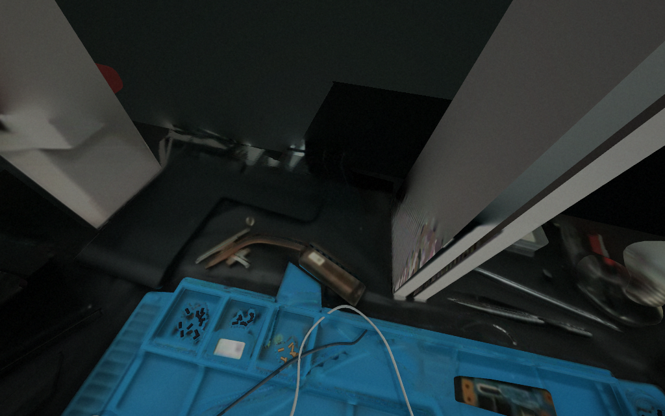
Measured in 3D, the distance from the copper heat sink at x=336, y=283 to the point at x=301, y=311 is 3.9 centimetres.
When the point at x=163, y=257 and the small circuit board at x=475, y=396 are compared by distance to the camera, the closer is the small circuit board at x=475, y=396.
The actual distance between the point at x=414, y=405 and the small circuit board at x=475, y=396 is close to 5.0 centimetres.
